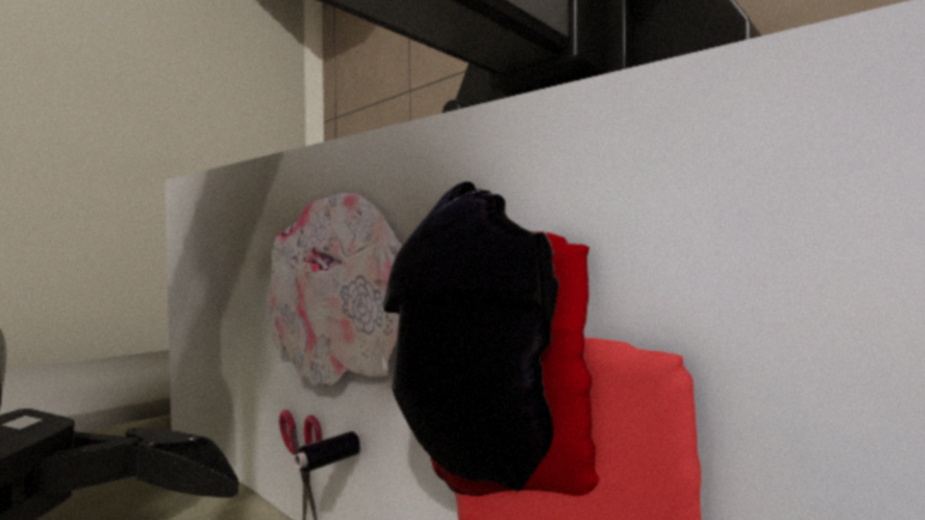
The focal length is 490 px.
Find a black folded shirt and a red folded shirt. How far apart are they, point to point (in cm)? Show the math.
Black folded shirt: pixel (482, 313), depth: about 28.2 cm
Red folded shirt: pixel (561, 365), depth: about 27.2 cm
Difference across the image: about 5.3 cm
Depth difference = 28.2 - 27.2 = 1.0 cm
Straight-line distance = sqrt(difference across the image^2 + depth difference^2) = sqrt(5.3^2 + 1.0^2) = 5.4 cm
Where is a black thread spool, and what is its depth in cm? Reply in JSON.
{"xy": [325, 450], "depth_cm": 44.4}
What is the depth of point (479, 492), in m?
0.33
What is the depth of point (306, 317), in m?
0.51
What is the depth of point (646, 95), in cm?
27.6
